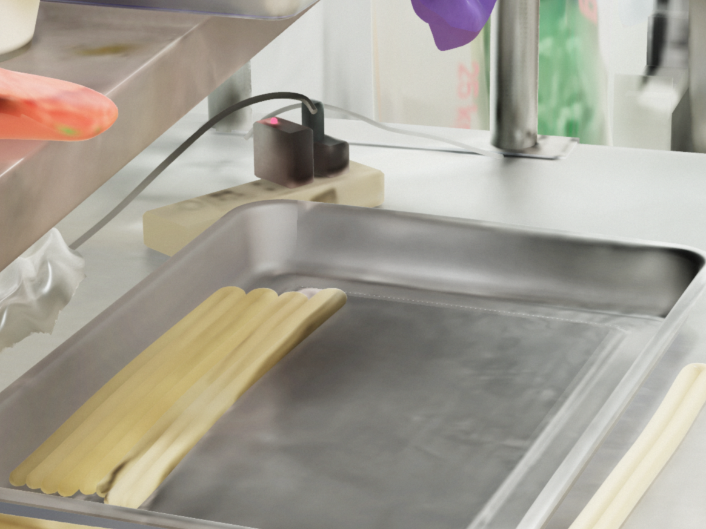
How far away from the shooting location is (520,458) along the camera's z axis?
4.760 feet

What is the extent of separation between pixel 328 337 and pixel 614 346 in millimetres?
186

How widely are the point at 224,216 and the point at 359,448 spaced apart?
1.024 feet

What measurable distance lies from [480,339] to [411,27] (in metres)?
0.941

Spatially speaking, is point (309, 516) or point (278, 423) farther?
point (278, 423)

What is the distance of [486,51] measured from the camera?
2.498m

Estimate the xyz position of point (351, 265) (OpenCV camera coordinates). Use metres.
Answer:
(-0.001, 0.001, 1.741)

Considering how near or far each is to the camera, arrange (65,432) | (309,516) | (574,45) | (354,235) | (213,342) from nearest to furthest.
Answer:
(309,516)
(65,432)
(213,342)
(354,235)
(574,45)

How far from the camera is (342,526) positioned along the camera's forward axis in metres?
1.371

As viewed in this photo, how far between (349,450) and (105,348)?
0.182 m

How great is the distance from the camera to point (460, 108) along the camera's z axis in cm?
252.3

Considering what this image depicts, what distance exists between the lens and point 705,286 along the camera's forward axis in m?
1.598

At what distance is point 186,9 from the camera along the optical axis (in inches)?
48.01

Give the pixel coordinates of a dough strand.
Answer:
[638, 461]

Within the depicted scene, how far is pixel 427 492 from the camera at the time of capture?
1.409 meters

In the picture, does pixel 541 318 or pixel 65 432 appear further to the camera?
pixel 541 318

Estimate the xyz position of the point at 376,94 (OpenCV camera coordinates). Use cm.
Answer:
(2.4, -17.6, 258.5)

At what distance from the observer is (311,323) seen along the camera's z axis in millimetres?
1632
